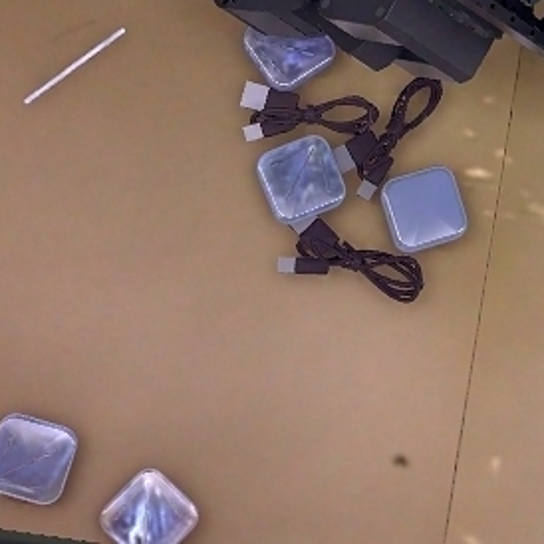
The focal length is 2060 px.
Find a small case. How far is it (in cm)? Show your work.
Position in the image: (421, 223)
Edges: (413, 173), (434, 246)
Apparent size = √((434 - 413)² + (246 - 173)²) = 76 px
Physical size ≈ 3.6 cm
Depth = focal length · physical size / apparent size = 2060 · 3.6 / 76 = 97.6 cm
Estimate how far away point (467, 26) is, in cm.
81.7
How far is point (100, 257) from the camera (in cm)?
95.9
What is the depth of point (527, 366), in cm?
98.3
